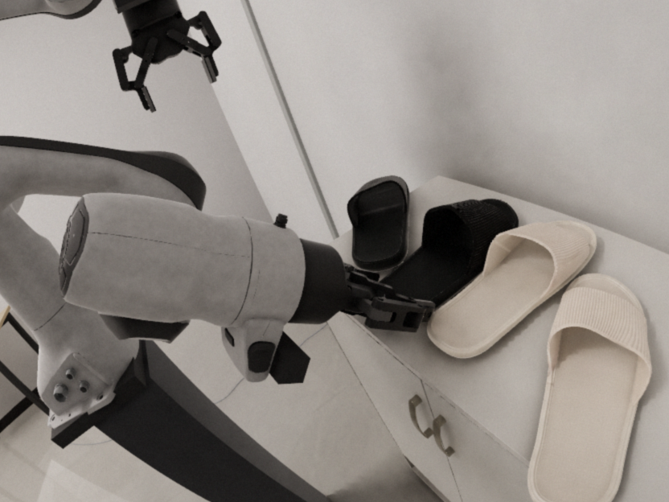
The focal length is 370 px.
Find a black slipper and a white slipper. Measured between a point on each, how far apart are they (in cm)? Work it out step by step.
Black slipper: pixel (381, 232), depth: about 54.8 cm
White slipper: pixel (528, 265), depth: about 40.4 cm
Gap in the image plane: about 17.9 cm
Depth gap = 54.8 - 40.4 = 14.4 cm
Total distance = sqrt(gap in the image plane^2 + depth gap^2) = sqrt(17.9^2 + 14.4^2) = 23.0 cm
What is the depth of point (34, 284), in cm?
32.9
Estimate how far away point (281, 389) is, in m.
1.519
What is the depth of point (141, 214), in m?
0.193
